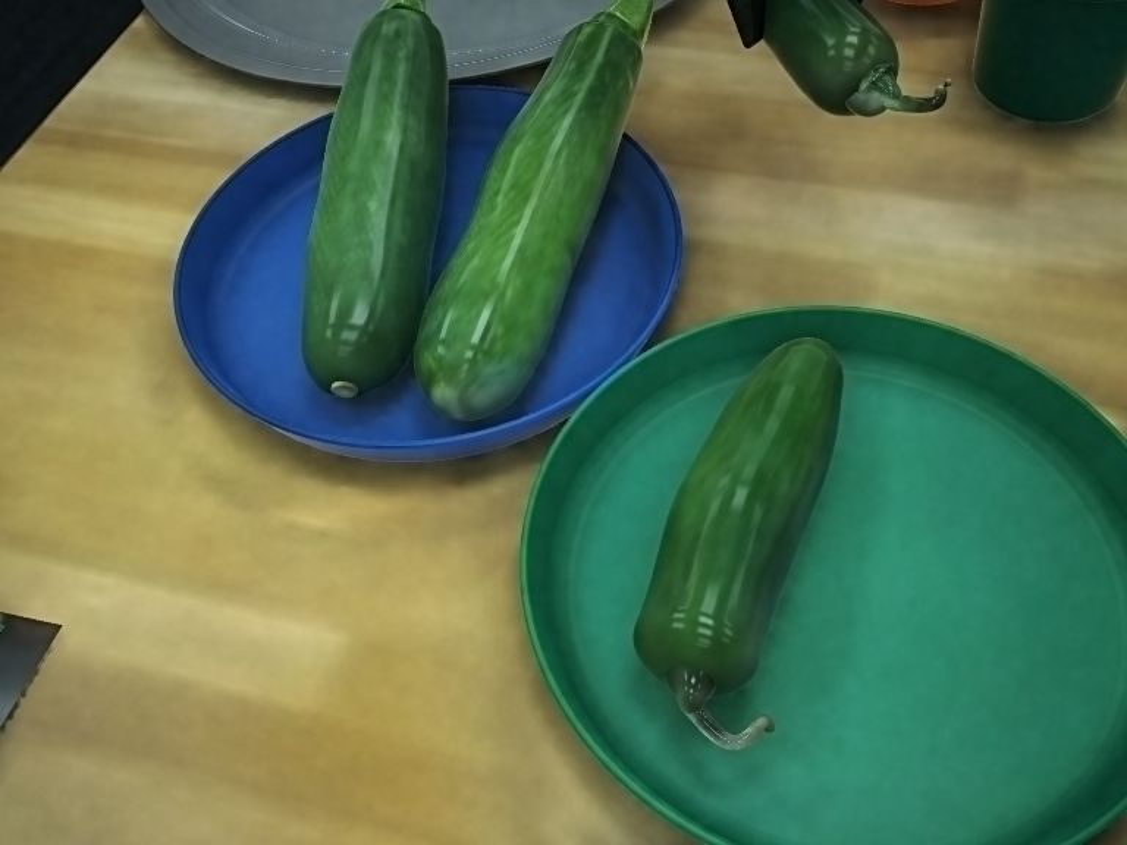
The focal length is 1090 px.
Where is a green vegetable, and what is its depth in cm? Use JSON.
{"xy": [703, 591], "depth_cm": 28.1}
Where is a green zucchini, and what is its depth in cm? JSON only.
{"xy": [386, 71], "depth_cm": 40.7}
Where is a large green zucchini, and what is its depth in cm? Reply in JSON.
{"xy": [521, 294], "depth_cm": 35.3}
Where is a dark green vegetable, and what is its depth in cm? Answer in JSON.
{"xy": [862, 52], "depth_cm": 31.7}
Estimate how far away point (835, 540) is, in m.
0.330
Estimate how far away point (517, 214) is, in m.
0.366
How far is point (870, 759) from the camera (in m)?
0.290
